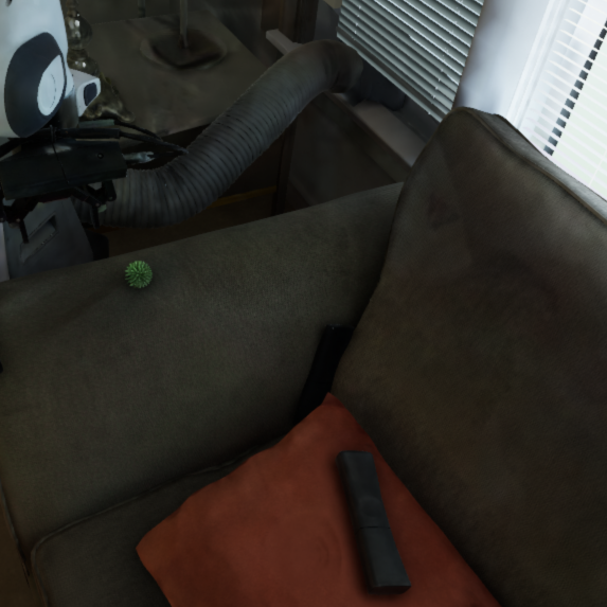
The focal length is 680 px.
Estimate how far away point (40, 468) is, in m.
0.947
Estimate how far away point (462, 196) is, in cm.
99.2
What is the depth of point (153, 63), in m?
1.811
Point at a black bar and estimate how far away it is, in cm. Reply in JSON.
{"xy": [319, 380], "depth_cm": 110.0}
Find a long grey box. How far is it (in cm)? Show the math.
Position in the image: (378, 568)
Edge pixels: (348, 450), (391, 594)
Size in pixels = sqrt((391 - 348)^2 + (594 - 450)^2) = 150 px
Actual size: about 19.1 cm
Distance = focal length * actual size / size in pixels = 680 * 19.1 / 150 = 86.6 cm
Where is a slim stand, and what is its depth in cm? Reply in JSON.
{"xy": [177, 56], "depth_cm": 182.6}
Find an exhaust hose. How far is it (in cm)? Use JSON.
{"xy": [337, 64], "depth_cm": 163.7}
